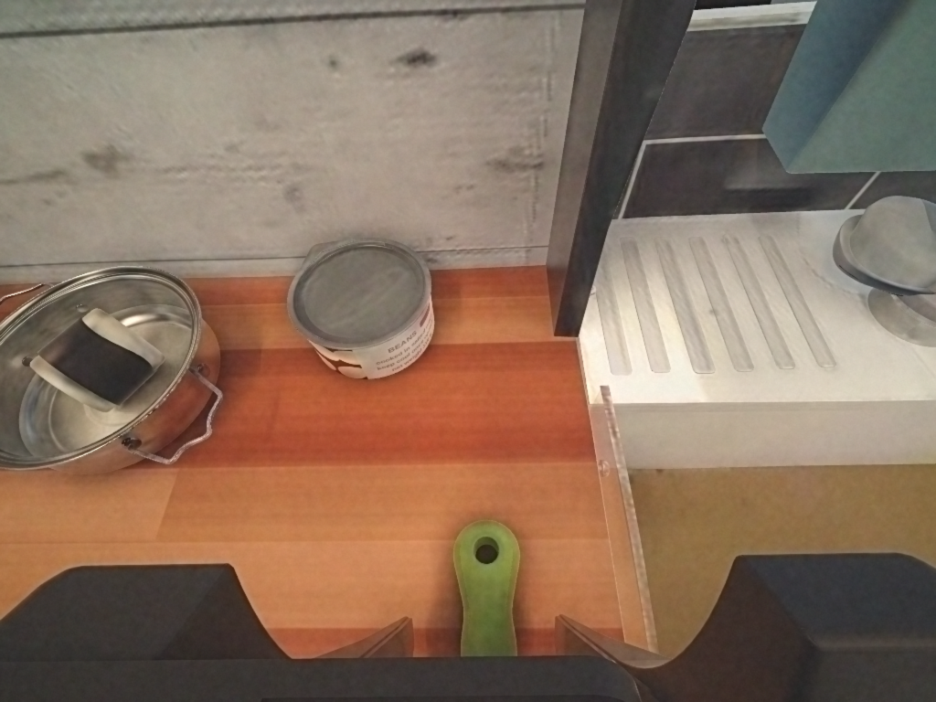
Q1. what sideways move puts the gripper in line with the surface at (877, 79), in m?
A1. Roughly 0.133 meters right.

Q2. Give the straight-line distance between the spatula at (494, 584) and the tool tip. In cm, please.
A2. 1.3 centimeters, roughly.

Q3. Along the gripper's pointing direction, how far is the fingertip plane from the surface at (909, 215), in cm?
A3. 9.9 centimeters or so.

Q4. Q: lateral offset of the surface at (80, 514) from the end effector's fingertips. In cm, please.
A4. From here, 16.5 centimeters left.

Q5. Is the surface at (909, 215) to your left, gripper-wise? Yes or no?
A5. no

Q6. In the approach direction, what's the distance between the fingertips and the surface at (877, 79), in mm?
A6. It's 68 millimeters.

